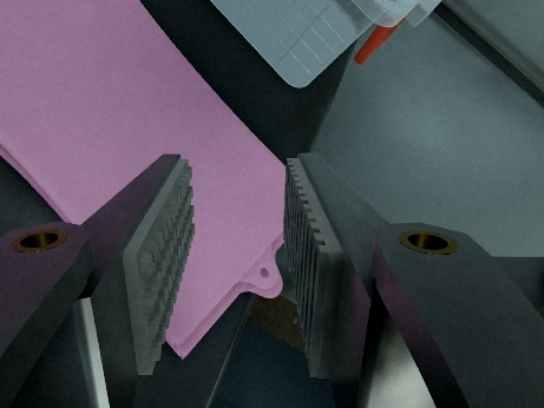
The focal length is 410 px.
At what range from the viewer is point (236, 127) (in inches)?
10.05

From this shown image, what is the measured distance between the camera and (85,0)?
228mm

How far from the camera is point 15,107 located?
0.615ft

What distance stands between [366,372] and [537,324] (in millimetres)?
19

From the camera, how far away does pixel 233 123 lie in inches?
10.04

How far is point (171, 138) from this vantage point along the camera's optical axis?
0.228 metres

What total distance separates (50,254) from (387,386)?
0.130 ft

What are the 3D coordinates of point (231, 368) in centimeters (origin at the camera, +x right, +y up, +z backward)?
(-8.3, -33.3, -80.5)

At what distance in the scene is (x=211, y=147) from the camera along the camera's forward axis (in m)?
0.241

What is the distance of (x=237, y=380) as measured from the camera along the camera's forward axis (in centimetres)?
80.3

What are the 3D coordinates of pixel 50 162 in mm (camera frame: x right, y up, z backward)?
(-106, 20, -188)

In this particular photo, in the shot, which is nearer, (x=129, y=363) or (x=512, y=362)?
(x=512, y=362)

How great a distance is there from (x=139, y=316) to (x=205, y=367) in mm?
160

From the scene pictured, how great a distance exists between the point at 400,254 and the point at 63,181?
184 mm

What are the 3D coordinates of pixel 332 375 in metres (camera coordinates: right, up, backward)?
(0.009, -0.026, -0.062)

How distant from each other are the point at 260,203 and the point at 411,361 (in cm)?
20.1

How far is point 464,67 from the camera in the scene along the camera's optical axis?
517 millimetres

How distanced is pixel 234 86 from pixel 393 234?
0.816ft

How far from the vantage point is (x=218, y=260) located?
217 mm
